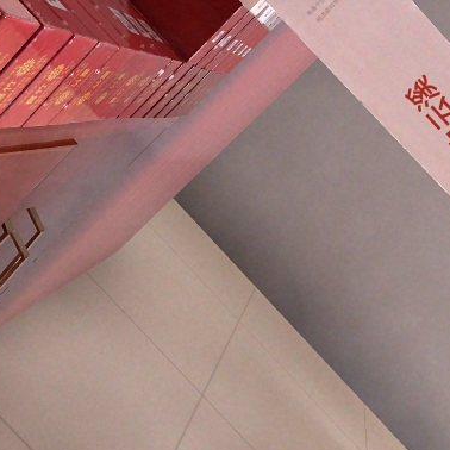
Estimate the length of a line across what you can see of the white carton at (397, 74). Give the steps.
Real size: about 9.1 cm
Edges: (364, 106), (441, 33)
Size in pixels = sqrt((441 - 364)^2 + (106 - 33)^2) = 106 px
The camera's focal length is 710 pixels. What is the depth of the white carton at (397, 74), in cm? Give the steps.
Depth = focal length * real size / size in pixels = 710 * 9.1 / 106 = 61.0 cm
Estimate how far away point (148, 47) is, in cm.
68.7
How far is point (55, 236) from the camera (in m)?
1.175
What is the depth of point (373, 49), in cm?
63.4
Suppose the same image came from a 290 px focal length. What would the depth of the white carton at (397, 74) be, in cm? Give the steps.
Depth = focal length * real size / size in pixels = 290 * 9.1 / 106 = 24.9 cm
